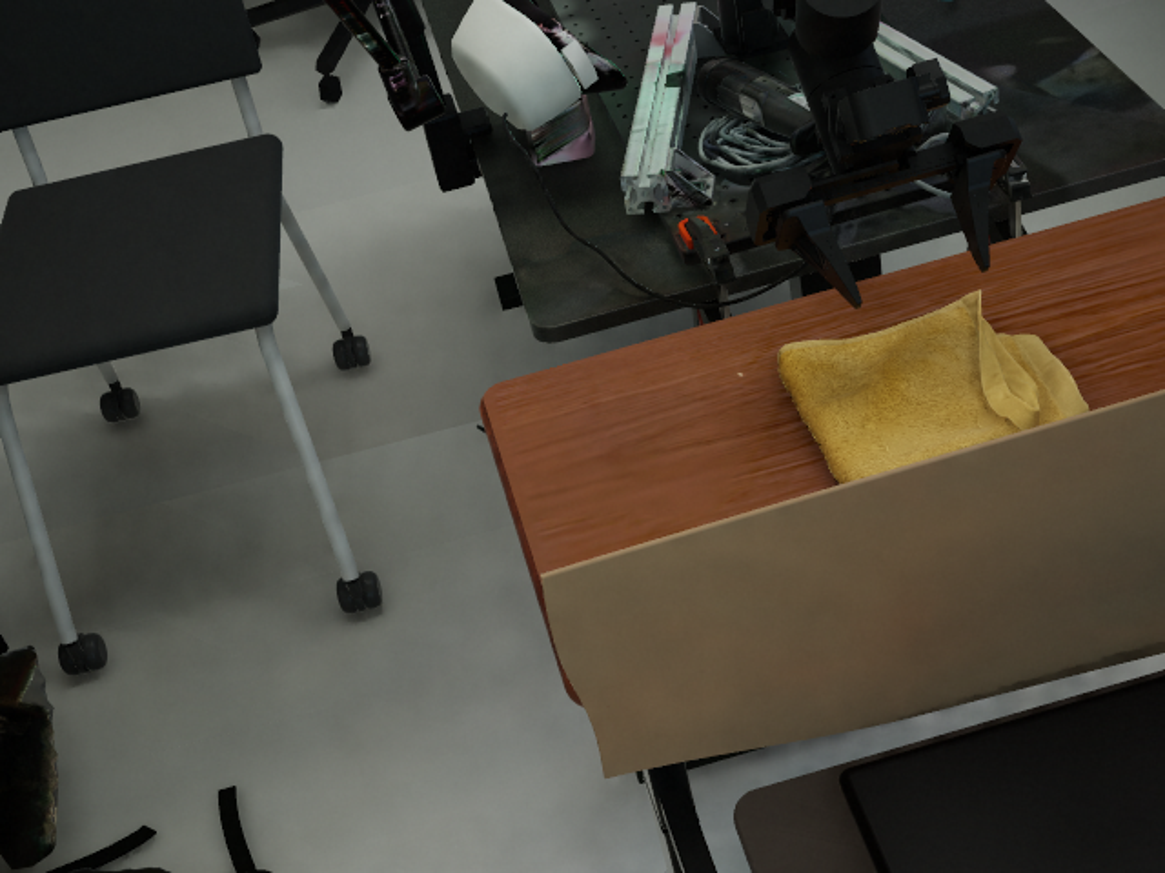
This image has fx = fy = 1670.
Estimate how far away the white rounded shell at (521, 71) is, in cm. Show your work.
Real size: about 16.0 cm
Edge pixels: (460, 23), (593, 129)
Size in pixels = sqrt((593 - 460)^2 + (129 - 23)^2) = 170 px
Depth = focal length * real size / size in pixels = 1670 * 16.0 / 170 = 157.2 cm
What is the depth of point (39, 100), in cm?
230.2
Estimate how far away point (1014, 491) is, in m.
0.940
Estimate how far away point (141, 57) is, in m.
2.286
